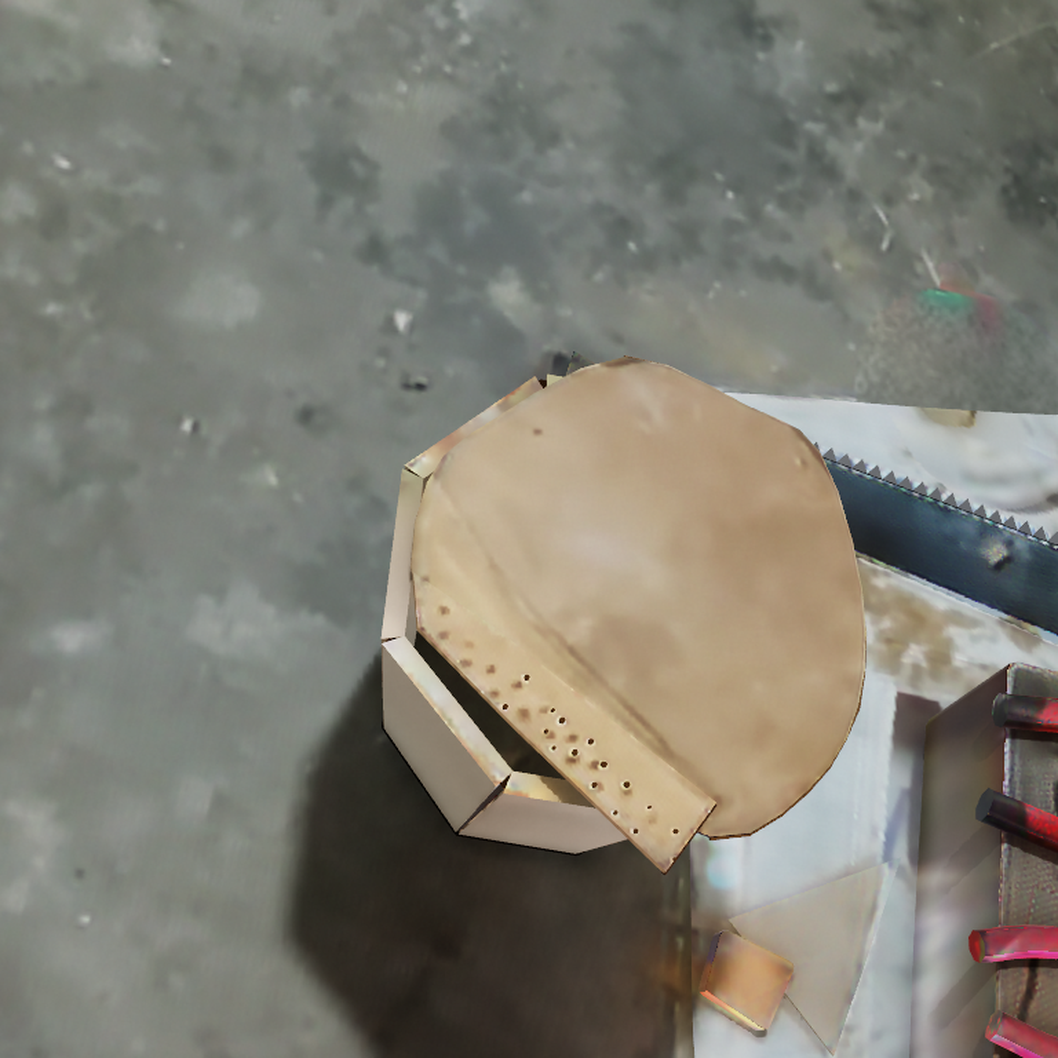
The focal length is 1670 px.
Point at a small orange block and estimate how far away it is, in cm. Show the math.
Location: (728, 966)
Endpoints: (705, 962), (781, 999)
Size in pixels = sqrt((781 - 705)^2 + (999 - 962)^2) = 85 px
Real size: about 3.6 cm
Distance from the camera = focal length * real size / size in pixels = 1670 * 3.6 / 85 = 70.7 cm
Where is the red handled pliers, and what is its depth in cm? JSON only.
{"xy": [1000, 944], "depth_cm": 65.7}
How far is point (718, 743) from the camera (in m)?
0.54
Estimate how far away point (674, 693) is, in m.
0.54
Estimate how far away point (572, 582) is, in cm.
55.0
